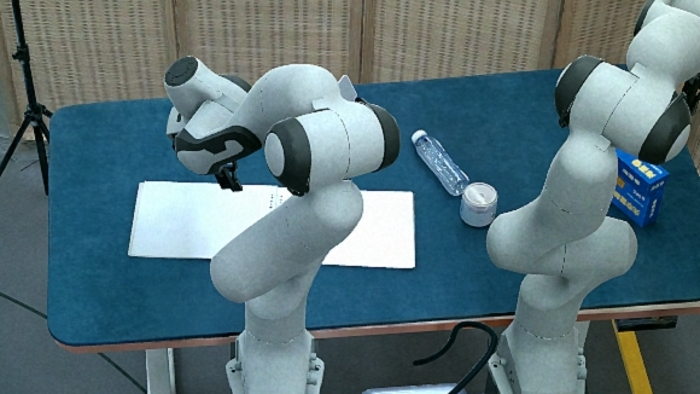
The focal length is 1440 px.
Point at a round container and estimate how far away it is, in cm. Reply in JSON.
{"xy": [482, 216], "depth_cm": 298.8}
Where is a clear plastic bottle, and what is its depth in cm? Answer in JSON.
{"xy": [431, 155], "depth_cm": 310.0}
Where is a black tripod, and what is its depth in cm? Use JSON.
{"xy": [29, 115], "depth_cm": 384.4}
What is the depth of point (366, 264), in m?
2.947
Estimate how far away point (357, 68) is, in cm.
392.3
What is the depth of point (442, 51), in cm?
379.5
